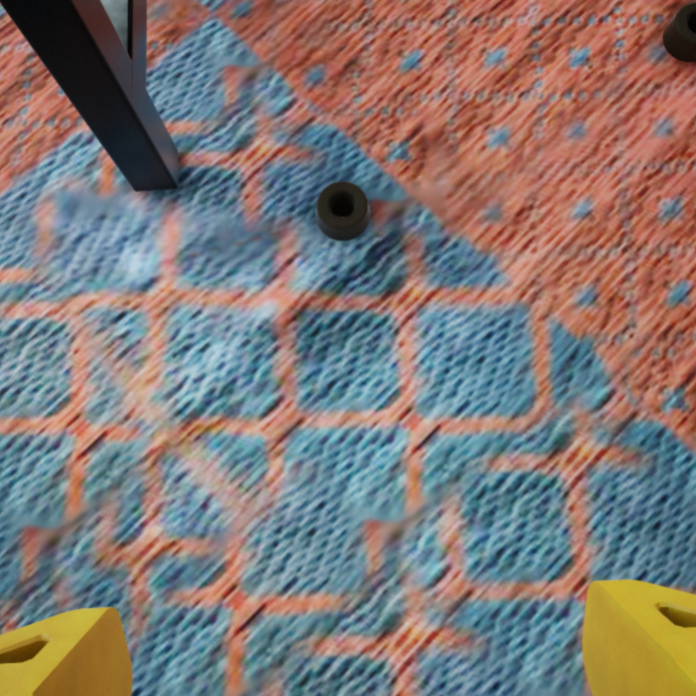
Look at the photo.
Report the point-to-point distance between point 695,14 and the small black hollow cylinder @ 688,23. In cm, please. roughly 0.5 cm
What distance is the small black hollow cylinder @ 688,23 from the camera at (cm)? roughly 35.0 cm
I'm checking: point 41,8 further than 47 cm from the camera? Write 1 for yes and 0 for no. 0
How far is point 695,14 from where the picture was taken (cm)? roughly 34.5 cm
